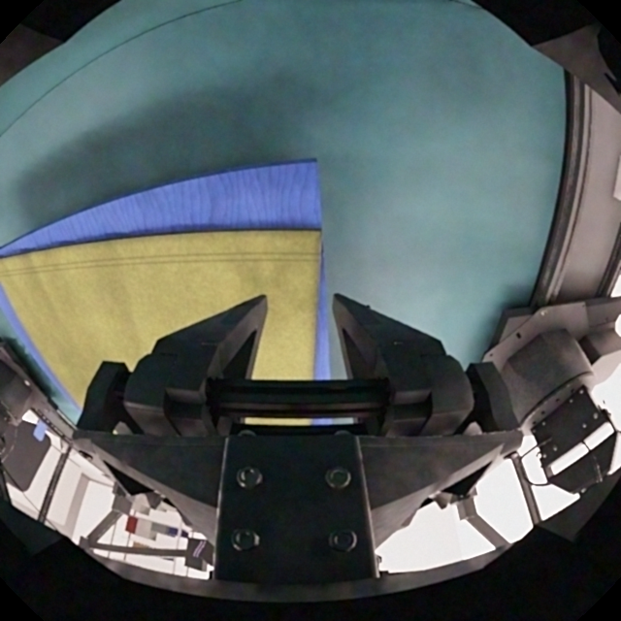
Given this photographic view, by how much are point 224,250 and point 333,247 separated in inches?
4.21

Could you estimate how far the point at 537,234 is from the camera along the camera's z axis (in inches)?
8.45

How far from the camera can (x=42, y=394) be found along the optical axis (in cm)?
35.5

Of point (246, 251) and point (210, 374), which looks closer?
point (210, 374)

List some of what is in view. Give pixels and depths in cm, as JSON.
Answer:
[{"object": "board", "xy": [227, 192], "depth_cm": 13.6}]

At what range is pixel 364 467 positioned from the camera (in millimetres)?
53

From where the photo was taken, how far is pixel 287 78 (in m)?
0.15

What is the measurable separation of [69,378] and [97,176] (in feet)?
0.74

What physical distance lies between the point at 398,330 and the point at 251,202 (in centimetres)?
9.9

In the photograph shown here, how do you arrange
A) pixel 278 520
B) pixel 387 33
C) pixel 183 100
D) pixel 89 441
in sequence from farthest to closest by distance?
pixel 183 100 → pixel 387 33 → pixel 89 441 → pixel 278 520

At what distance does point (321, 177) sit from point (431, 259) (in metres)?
0.12

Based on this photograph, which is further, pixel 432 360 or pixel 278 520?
pixel 432 360

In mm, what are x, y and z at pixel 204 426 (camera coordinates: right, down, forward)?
(-32, 35, 75)

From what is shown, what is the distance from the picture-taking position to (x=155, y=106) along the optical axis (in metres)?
0.15

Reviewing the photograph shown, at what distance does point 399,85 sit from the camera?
15.1cm

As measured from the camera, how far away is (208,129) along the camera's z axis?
0.17 m

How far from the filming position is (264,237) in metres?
0.15

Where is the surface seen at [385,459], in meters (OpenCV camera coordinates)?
(0.017, 0.033, 0.055)
